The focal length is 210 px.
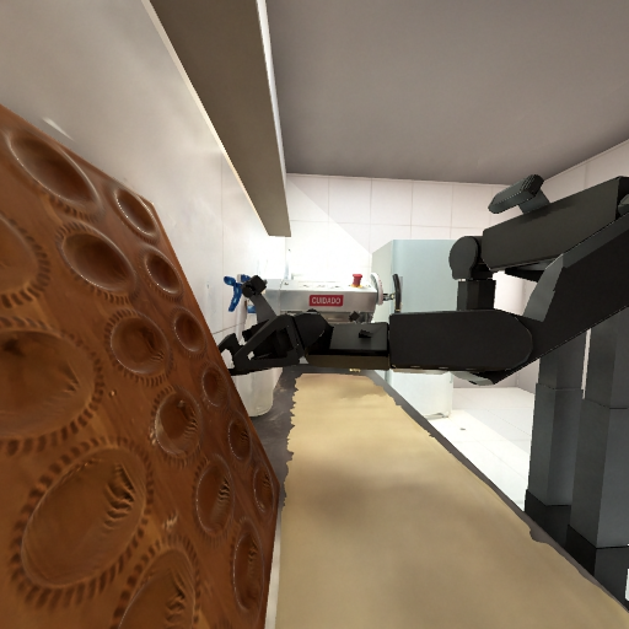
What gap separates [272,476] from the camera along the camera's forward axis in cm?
27.7

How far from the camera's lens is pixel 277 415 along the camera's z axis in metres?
0.483

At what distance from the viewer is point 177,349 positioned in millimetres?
195

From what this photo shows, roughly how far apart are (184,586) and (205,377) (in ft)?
0.479

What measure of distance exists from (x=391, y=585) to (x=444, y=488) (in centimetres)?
15.2

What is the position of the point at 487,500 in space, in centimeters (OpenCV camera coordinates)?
(22.7, 24.5, 28.1)

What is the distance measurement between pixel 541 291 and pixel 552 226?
9.04 inches

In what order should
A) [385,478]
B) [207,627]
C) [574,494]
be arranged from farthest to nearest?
[574,494] > [385,478] > [207,627]

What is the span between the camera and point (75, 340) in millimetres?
116

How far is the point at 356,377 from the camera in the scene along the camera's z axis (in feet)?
2.385

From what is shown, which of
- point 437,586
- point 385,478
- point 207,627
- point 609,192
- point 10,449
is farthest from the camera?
point 609,192

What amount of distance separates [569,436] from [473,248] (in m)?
0.540

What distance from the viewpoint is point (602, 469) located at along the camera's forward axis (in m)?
0.446

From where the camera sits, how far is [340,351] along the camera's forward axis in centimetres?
37.2

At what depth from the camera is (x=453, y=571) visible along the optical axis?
0.206 metres

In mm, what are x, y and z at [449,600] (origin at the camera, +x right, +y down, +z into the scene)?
(117, 249, 186)

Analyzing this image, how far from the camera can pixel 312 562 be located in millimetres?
211

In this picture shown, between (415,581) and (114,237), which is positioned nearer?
(114,237)

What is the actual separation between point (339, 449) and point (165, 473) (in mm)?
307

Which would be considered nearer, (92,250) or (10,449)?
(10,449)

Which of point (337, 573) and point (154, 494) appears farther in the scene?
point (337, 573)

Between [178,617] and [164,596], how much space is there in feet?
0.043

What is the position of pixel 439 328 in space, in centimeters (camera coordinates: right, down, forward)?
(17.6, 2.0, 30.0)
